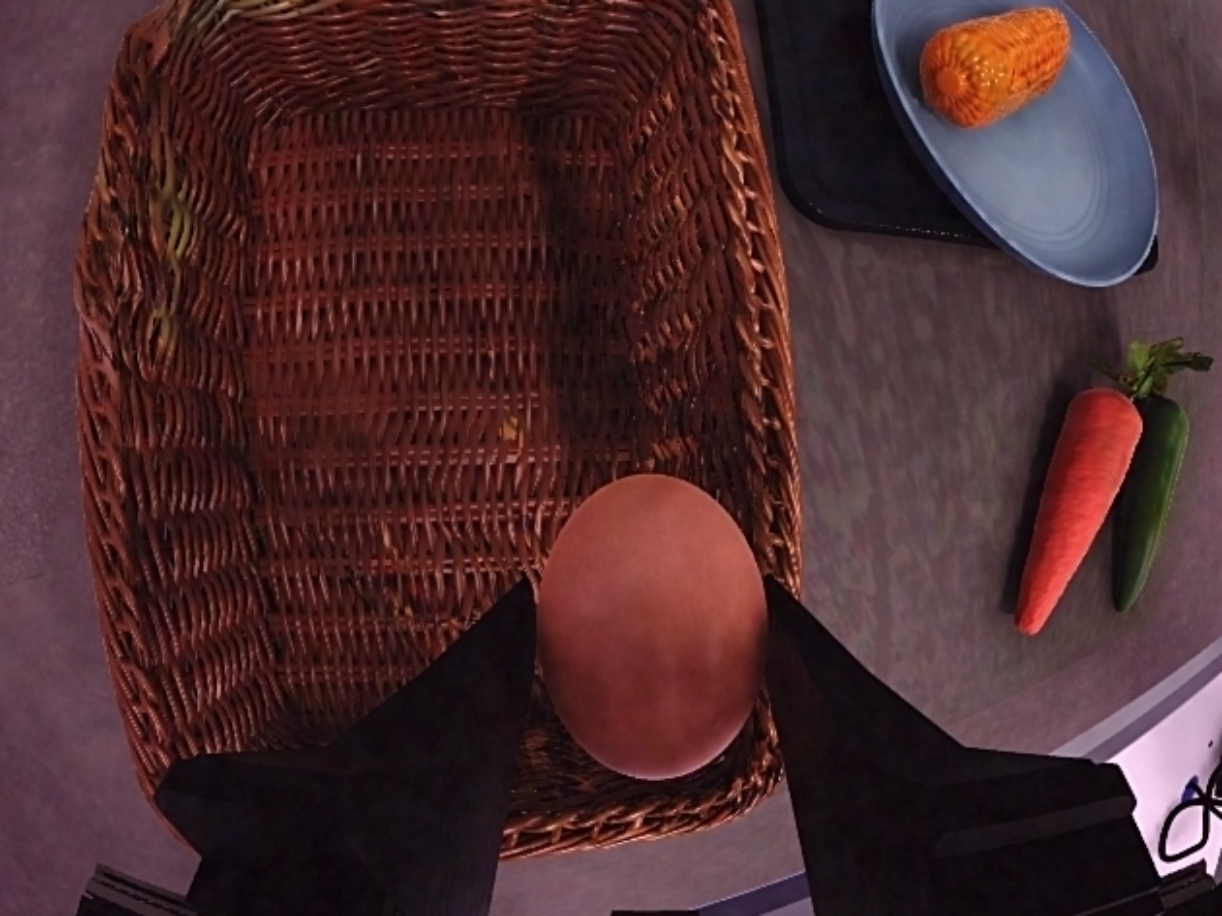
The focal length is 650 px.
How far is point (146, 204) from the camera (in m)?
0.142
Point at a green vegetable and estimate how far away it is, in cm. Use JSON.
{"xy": [1164, 463], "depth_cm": 27.8}
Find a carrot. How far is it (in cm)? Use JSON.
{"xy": [1064, 531], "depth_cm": 25.7}
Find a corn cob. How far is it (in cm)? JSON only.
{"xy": [967, 74], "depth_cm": 21.5}
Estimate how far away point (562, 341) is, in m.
0.217
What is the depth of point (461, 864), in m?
0.087
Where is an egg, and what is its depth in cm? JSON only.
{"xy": [694, 636], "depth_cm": 10.3}
